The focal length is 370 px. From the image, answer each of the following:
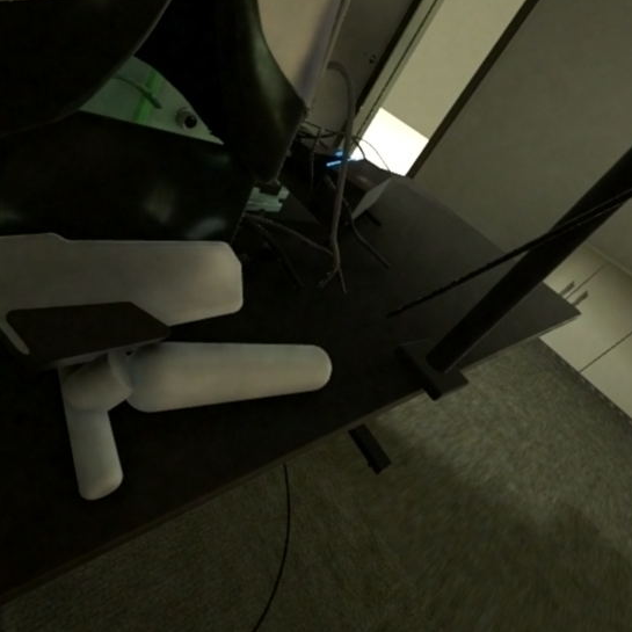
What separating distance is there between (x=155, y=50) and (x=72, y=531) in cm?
22.6

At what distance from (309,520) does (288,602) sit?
0.598ft

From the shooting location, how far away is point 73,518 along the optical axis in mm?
154

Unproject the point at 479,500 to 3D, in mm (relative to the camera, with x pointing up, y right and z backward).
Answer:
(-624, 560, -1429)

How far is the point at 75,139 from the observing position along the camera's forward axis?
149 millimetres

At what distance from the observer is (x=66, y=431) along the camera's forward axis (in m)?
0.17

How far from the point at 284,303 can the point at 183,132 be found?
0.578ft

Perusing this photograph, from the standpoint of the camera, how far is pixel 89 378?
16.6cm

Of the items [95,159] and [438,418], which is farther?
[438,418]

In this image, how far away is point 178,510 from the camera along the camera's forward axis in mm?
183

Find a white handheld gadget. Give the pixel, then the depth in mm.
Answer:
(94, 331), 159 mm

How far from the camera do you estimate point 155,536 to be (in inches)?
32.64

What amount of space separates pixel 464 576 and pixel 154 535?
2.853 ft

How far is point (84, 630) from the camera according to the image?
685 millimetres

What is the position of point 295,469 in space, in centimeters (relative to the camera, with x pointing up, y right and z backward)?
(-42.0, -6.6, -111.8)

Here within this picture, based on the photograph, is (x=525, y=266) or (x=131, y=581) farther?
(x=131, y=581)

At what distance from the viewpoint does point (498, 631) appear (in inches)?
43.92

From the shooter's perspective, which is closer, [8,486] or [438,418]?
[8,486]
